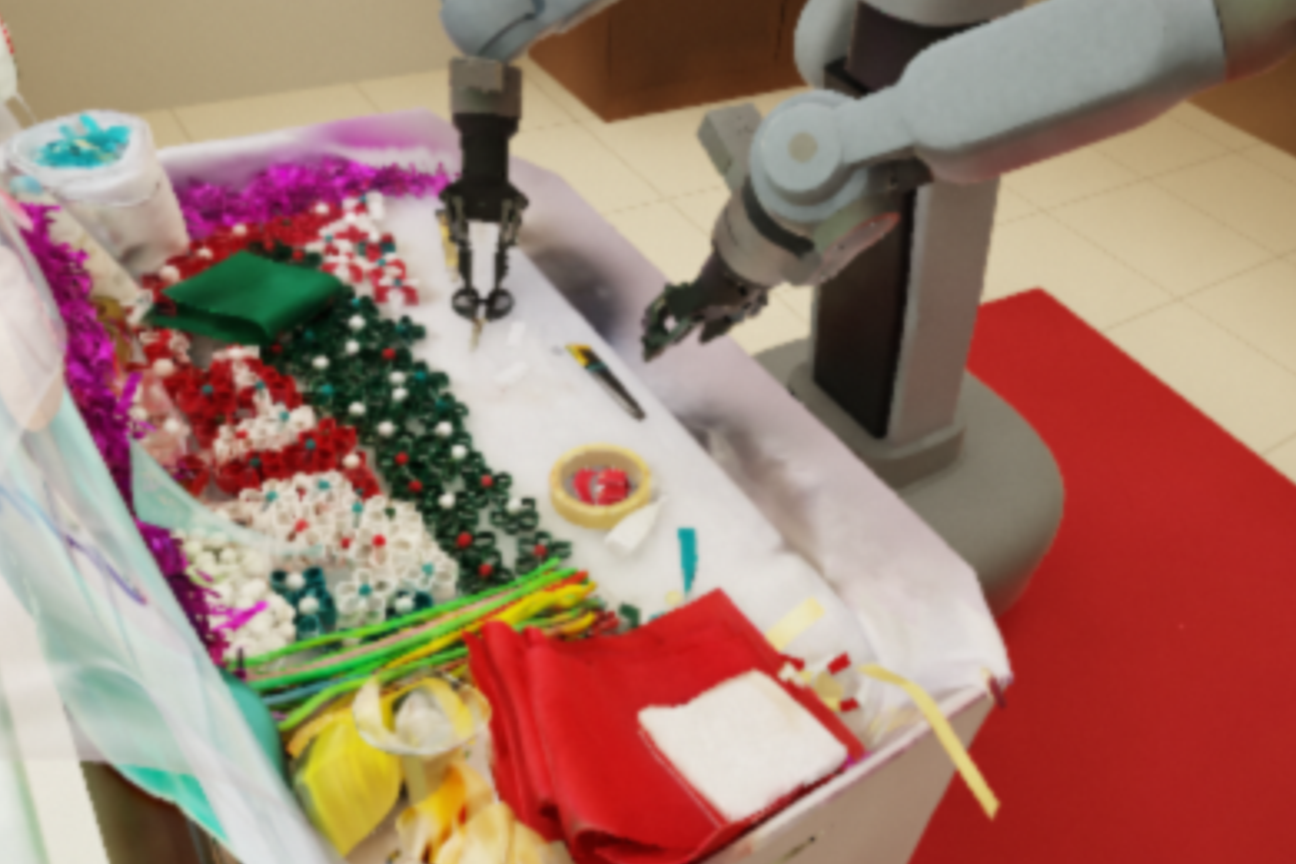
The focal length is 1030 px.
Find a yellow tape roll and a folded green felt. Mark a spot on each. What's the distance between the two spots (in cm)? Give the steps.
Yellow tape roll: at (633, 460), depth ≈ 96.3 cm
Folded green felt: at (257, 284), depth ≈ 105.4 cm
Gap in the image plane ≈ 43.6 cm
Depth gap = 105.4 - 96.3 = 9.1 cm
Straight-line distance = sqrt(gap in the image plane^2 + depth gap^2) = sqrt(43.6^2 + 9.1^2) = 44.5 cm
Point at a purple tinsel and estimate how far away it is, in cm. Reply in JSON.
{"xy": [264, 194], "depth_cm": 121.1}
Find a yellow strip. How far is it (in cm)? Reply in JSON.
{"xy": [968, 775], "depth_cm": 69.2}
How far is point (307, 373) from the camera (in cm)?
100.6
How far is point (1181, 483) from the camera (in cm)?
197.5
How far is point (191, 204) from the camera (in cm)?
117.6
